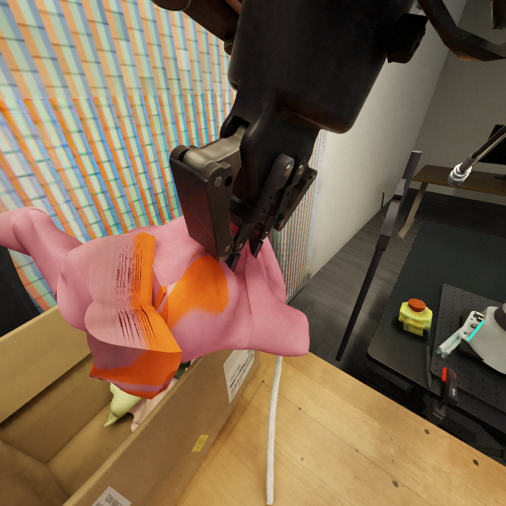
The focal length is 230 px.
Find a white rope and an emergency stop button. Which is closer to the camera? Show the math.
White rope: pixel (273, 423), depth ≈ 42.2 cm
Emergency stop button: pixel (419, 316), depth ≈ 70.7 cm
Depths: 42.2 < 70.7
Answer: white rope
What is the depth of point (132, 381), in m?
0.096
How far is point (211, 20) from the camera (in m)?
0.145
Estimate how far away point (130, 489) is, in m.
0.247
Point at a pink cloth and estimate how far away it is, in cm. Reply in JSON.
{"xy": [143, 319], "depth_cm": 10.9}
